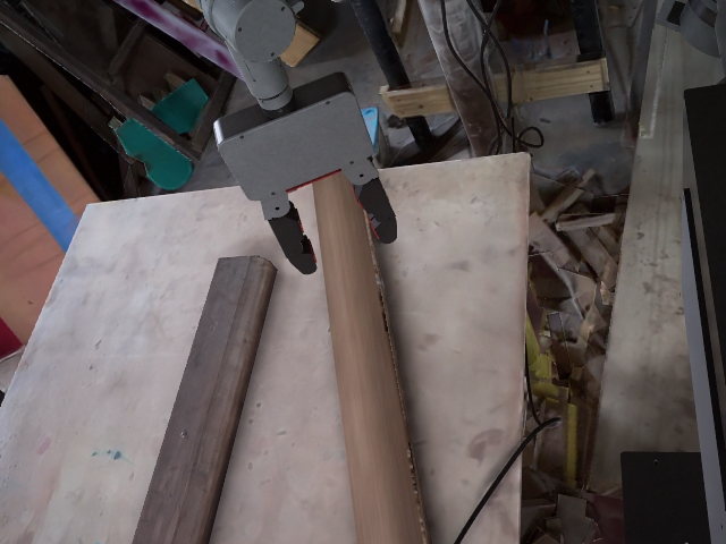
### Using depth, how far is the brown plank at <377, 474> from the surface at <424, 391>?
0.5 feet.

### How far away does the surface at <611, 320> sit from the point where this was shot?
5.8 feet.

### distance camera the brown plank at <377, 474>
3.3 feet.

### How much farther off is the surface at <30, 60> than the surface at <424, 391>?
4.6 feet.

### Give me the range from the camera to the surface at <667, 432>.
5.3 feet.

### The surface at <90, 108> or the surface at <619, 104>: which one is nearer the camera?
The surface at <619, 104>.

